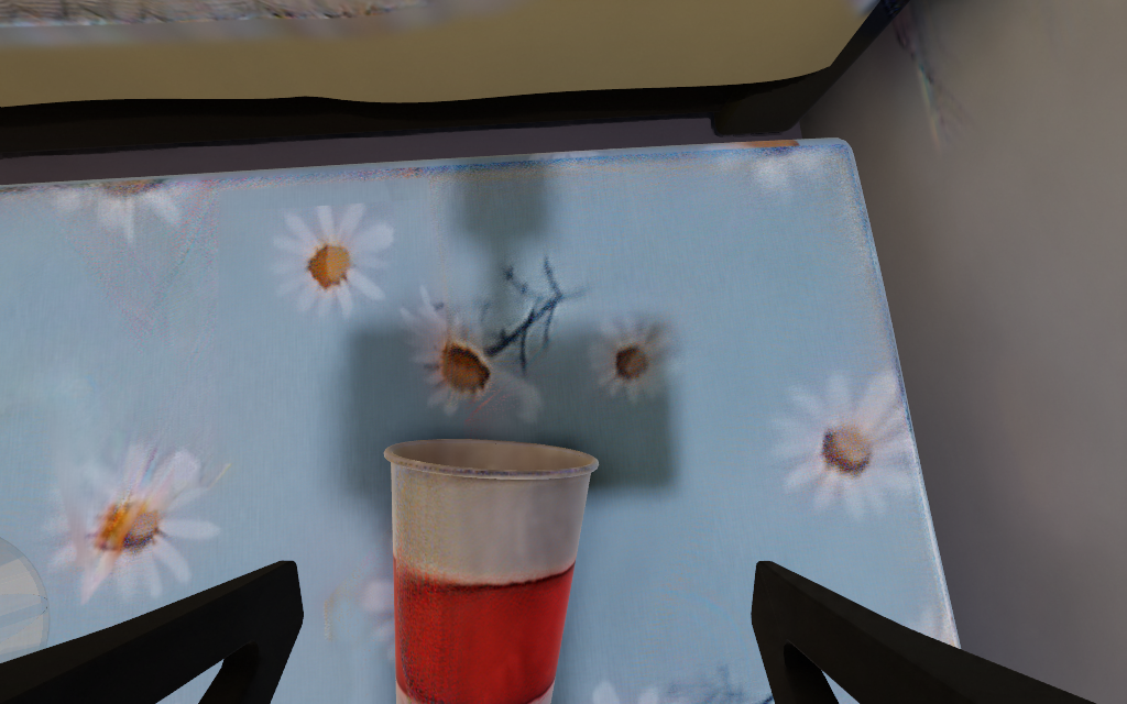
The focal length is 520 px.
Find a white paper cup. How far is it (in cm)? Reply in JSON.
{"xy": [511, 542], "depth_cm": 16.0}
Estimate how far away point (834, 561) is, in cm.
23.0
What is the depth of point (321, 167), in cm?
25.6
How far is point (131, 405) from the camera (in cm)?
22.7
